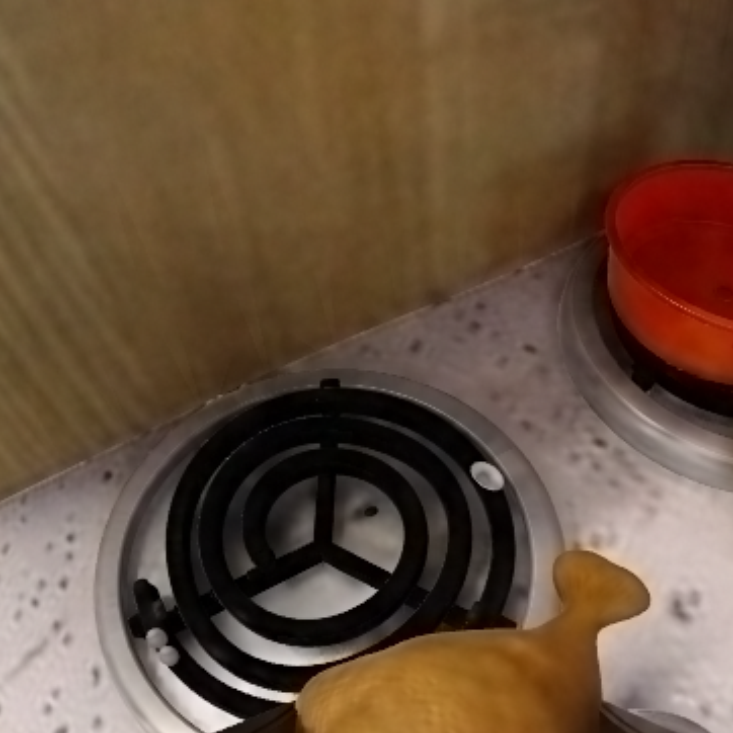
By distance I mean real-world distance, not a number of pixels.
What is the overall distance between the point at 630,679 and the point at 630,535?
0.142 ft

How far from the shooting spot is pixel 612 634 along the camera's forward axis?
0.557 feet

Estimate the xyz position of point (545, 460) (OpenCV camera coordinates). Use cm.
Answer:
(5.4, 2.9, 20.9)

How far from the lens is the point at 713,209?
239mm

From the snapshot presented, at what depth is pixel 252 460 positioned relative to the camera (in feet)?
0.66

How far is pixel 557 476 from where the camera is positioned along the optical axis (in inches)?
8.06

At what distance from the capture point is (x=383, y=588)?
6.62 inches

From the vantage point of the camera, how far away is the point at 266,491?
191mm

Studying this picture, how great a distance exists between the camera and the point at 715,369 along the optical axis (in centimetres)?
19.1

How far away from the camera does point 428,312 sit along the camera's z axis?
0.26 meters

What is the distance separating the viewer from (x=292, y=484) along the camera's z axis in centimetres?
19.8

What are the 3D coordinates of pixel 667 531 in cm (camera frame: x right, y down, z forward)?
(8.6, 4.8, 18.7)

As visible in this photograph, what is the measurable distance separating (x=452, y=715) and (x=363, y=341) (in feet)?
0.56

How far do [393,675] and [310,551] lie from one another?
0.288ft

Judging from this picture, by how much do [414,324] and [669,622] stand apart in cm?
13.5

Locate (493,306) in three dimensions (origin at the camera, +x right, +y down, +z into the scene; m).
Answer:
(0.046, -0.022, 0.256)
